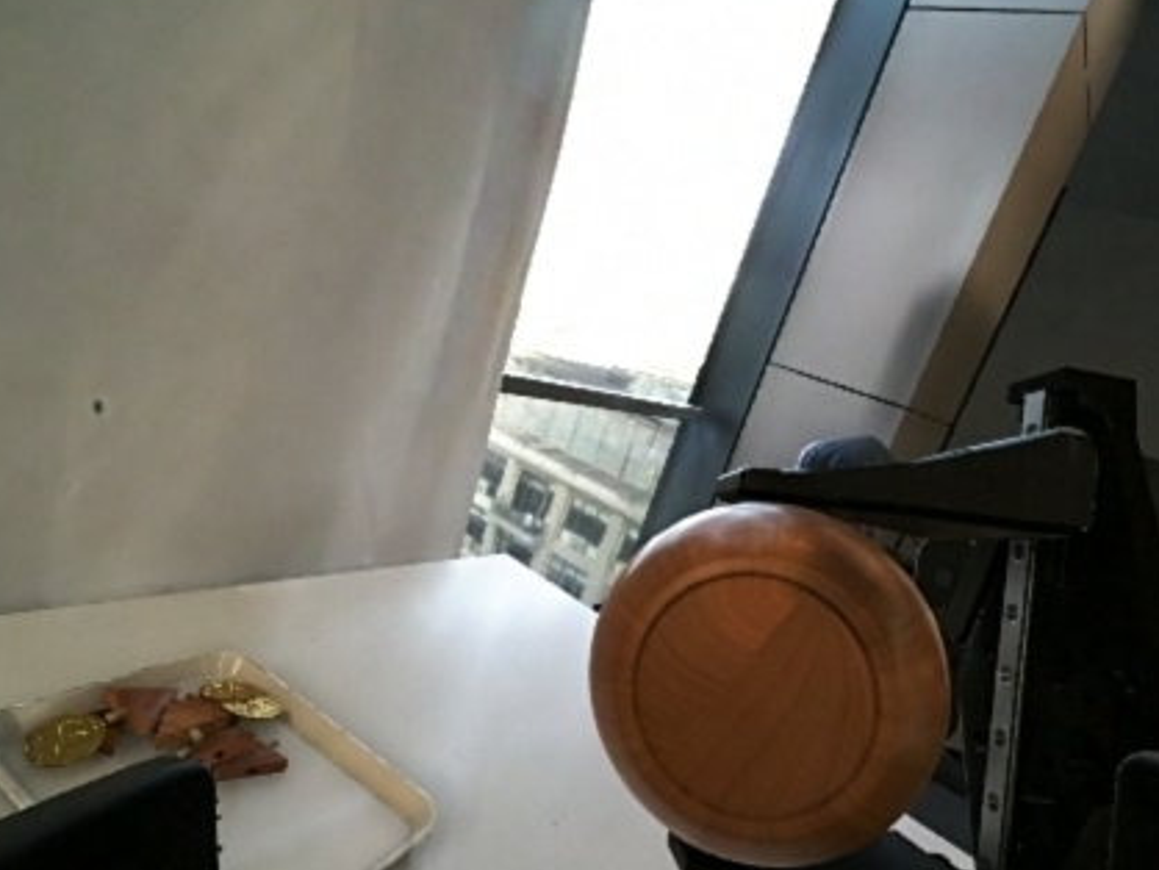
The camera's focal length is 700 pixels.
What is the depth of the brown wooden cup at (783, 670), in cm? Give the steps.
True span ≈ 6.8 cm
Endpoints: (646, 809), (895, 559)
Span in pixels = sqrt((895 - 646)^2 + (809 - 559)^2) = 353 px
Depth = focal length * true span / span in pixels = 700 * 6.8 / 353 = 13.5 cm
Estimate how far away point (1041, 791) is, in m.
0.170
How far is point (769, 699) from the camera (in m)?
0.126
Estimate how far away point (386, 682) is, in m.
0.602
